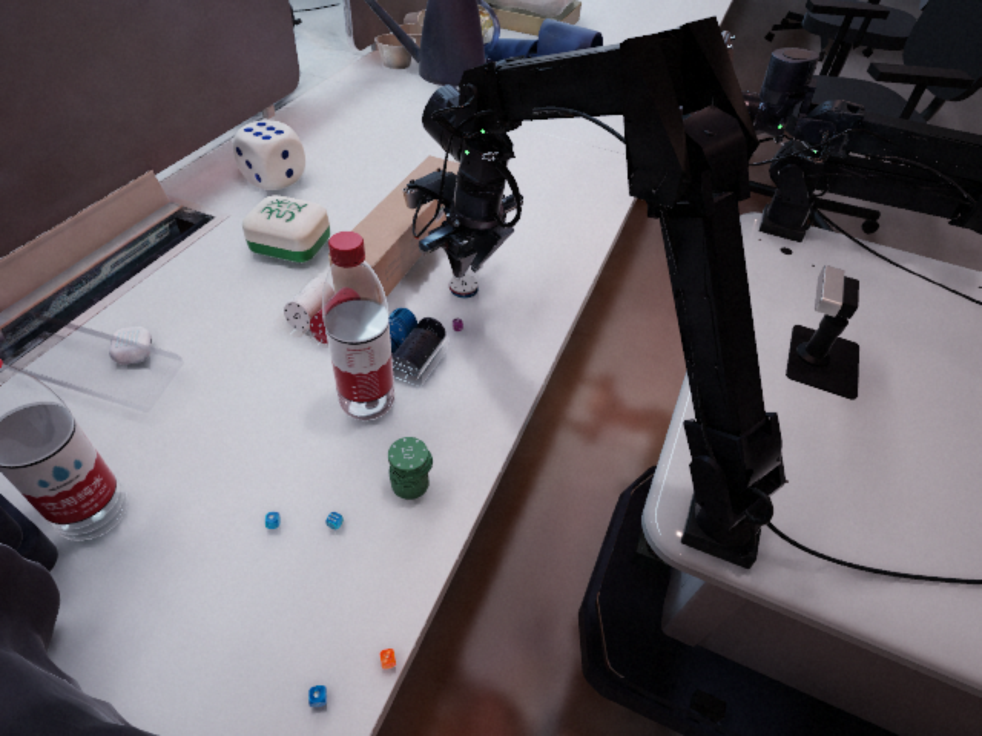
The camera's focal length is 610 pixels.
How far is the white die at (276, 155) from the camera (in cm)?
94.0
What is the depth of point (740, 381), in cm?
49.6
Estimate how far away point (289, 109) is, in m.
1.184
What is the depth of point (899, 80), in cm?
167.4
